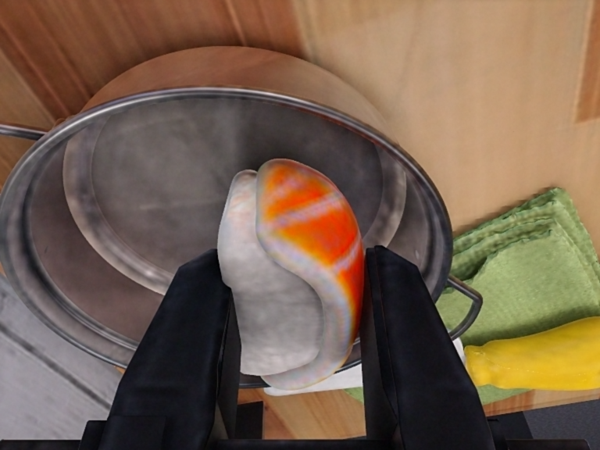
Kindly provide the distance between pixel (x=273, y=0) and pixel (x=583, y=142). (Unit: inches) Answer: 3in
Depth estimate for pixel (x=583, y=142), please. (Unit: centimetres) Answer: Around 12cm.
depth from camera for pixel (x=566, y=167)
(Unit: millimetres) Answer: Approximately 126mm.
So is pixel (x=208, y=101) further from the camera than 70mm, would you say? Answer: yep
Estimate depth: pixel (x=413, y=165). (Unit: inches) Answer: Approximately 3in.
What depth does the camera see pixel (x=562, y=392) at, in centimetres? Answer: Around 22cm.
